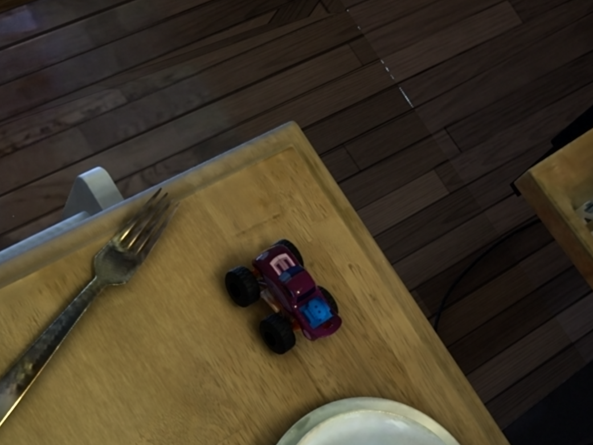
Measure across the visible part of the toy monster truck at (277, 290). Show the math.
Actual size ≈ 6.9 cm
Endpoints: (253, 258), (314, 341)
Apparent size = √((314 - 253)² + (341 - 258)²) = 103 px
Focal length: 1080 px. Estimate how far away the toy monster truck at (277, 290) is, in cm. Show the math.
Distance = focal length × actual size / apparent size = 1080 × 6.9 / 103 = 72.3 cm
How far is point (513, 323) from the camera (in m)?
1.926
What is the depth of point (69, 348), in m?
0.699
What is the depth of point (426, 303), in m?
1.880
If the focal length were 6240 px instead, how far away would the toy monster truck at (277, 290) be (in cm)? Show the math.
Distance = focal length × actual size / apparent size = 6240 × 6.9 / 103 = 418.0 cm
